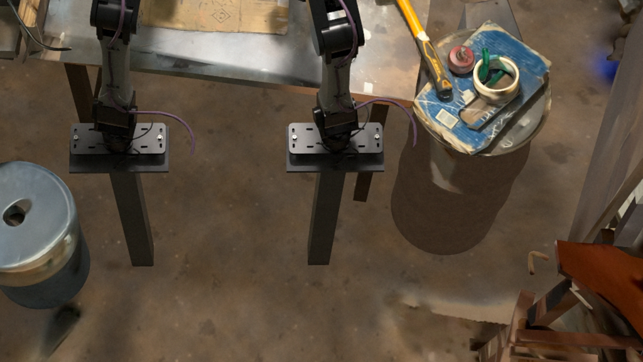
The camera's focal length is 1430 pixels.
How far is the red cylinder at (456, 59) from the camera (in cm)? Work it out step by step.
Physical size ≈ 6.3 cm
Edge pixels: (446, 59), (475, 59)
Size in pixels = 475 − 446 = 29 px
Depth = focal length × physical size ÷ size in pixels = 1430 × 6.3 ÷ 29 = 310.7 cm
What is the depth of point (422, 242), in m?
3.753
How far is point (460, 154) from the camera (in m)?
3.186
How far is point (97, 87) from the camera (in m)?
3.702
